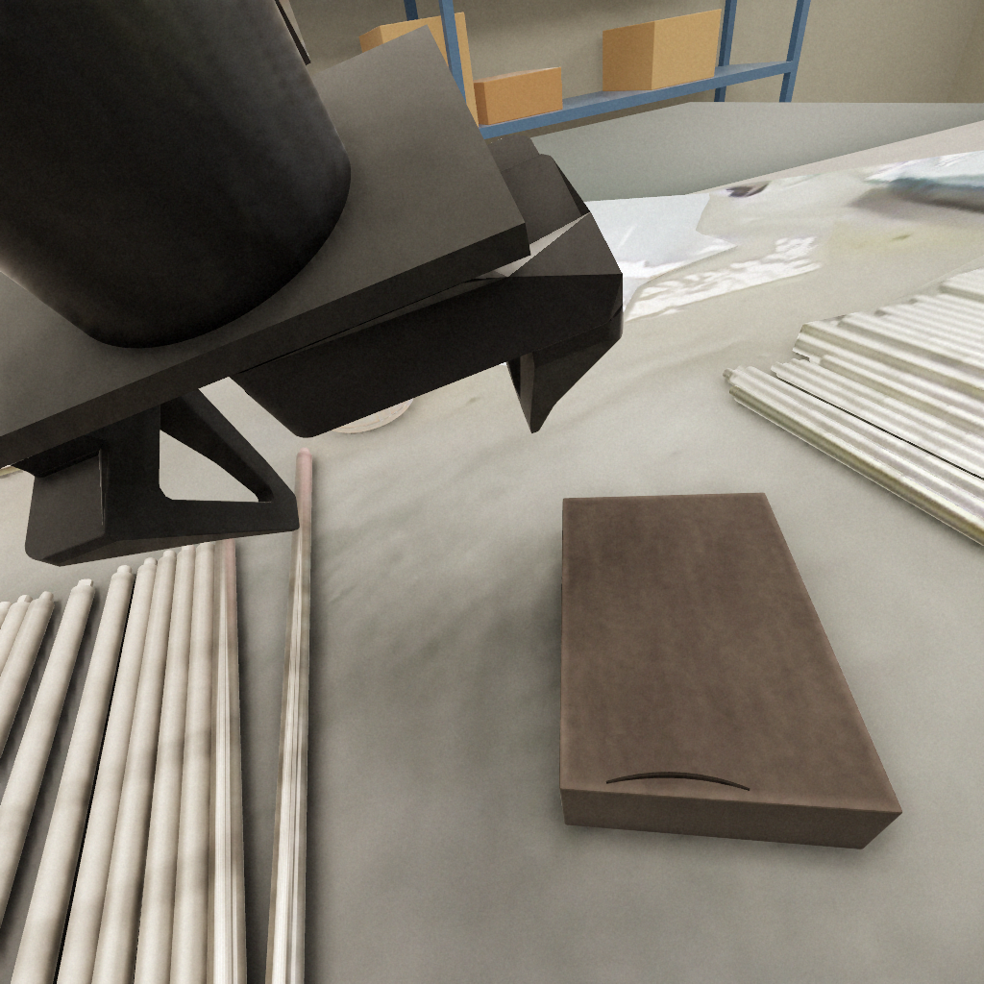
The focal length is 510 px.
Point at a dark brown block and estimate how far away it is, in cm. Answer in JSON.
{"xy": [701, 610], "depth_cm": 14.4}
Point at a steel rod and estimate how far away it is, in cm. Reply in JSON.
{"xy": [283, 864], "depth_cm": 12.6}
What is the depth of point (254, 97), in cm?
6.5
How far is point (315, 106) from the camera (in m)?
0.077
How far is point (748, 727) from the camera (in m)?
0.119
